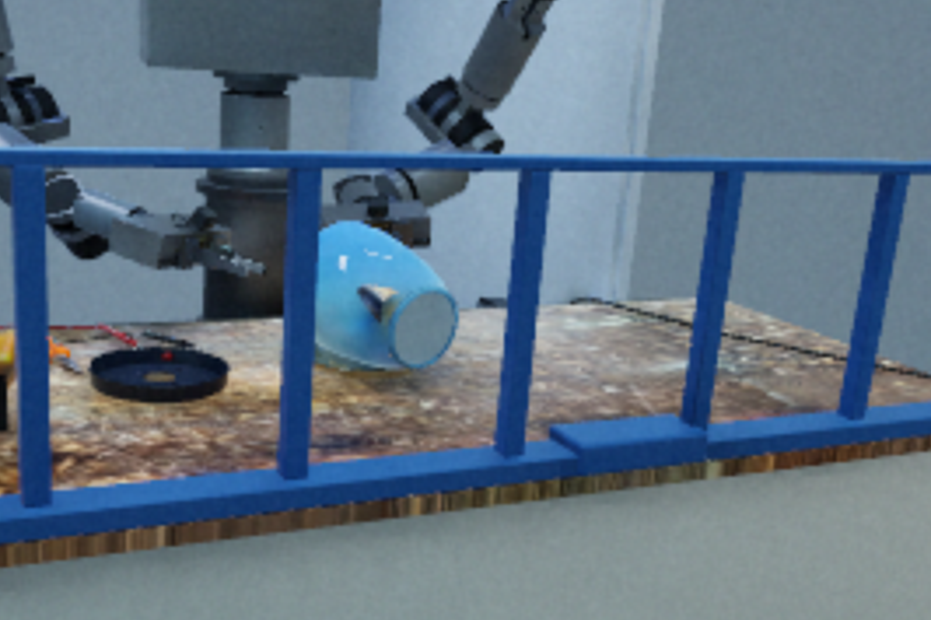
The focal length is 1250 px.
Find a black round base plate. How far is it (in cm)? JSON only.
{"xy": [103, 369], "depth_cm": 142.1}
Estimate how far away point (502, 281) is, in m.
2.77
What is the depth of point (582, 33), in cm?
242.6
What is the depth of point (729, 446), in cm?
128.3
